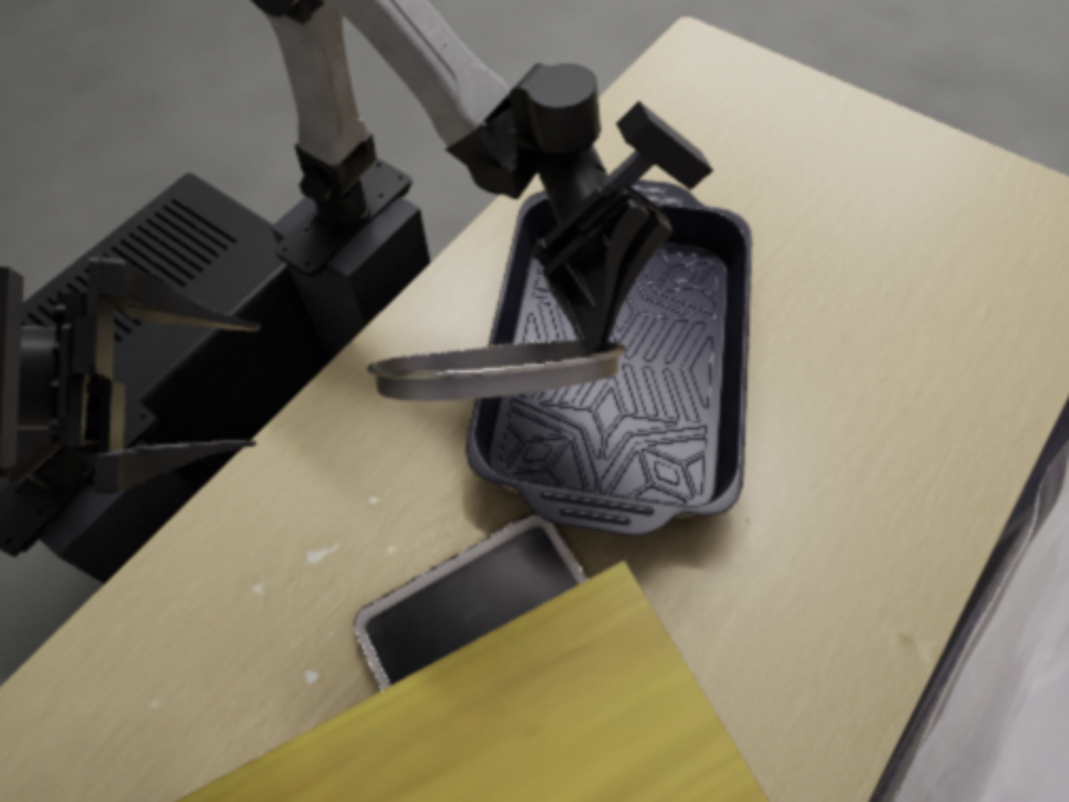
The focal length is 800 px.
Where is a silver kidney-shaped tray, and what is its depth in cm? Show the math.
Location: (551, 367)
Edge pixels: (376, 384), (619, 357)
Apparent size = √((619 - 376)² + (384 - 357)²) = 244 px
True size ≈ 17.5 cm
Depth = focal length · true size / apparent size = 800 · 17.5 / 244 = 57.4 cm
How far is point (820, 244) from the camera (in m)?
1.009
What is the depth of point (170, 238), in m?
1.164
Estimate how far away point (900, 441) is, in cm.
86.8
